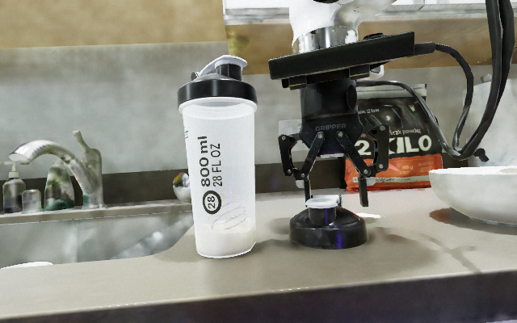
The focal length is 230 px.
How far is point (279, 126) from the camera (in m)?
0.82
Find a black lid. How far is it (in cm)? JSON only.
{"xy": [222, 81], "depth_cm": 23.1}
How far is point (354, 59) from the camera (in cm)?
21.2
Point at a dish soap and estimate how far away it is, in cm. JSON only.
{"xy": [63, 194], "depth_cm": 69.3}
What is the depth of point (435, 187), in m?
0.33
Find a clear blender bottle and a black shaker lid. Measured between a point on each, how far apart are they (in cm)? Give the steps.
Clear blender bottle: pixel (233, 161), depth ~ 23.9 cm
Black shaker lid: pixel (322, 213), depth ~ 25.4 cm
Gap in the image plane ~ 11.6 cm
Depth gap = 25.4 - 23.9 = 1.5 cm
Total distance = sqrt(gap in the image plane**2 + depth gap**2) = sqrt(11.6**2 + 1.5**2) = 11.7 cm
